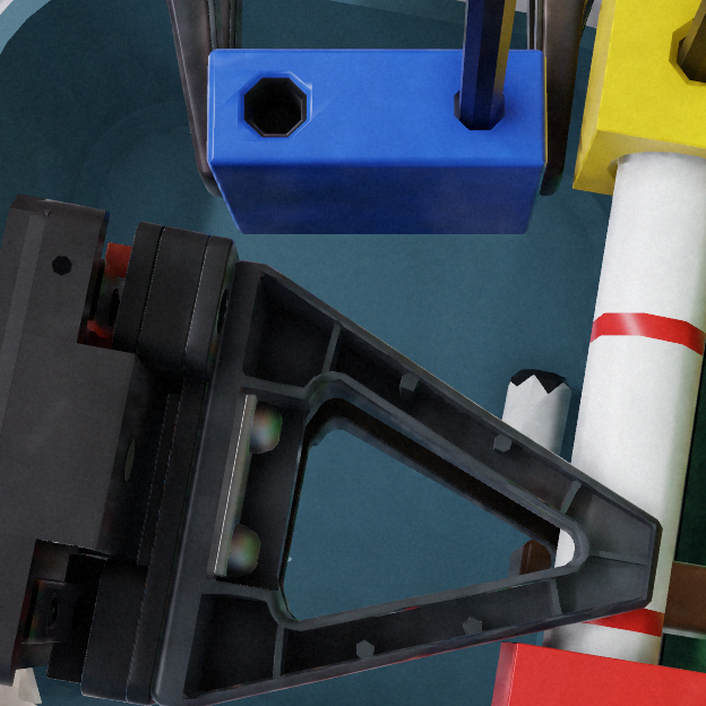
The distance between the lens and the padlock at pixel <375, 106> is 26 cm.
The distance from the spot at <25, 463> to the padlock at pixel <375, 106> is 10 cm.
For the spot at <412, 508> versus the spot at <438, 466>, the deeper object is the spot at <412, 508>.
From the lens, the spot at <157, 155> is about 45 cm away.
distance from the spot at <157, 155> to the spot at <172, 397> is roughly 24 cm
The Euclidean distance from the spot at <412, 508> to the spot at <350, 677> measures 5 cm.
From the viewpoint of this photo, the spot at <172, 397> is 21 cm away.
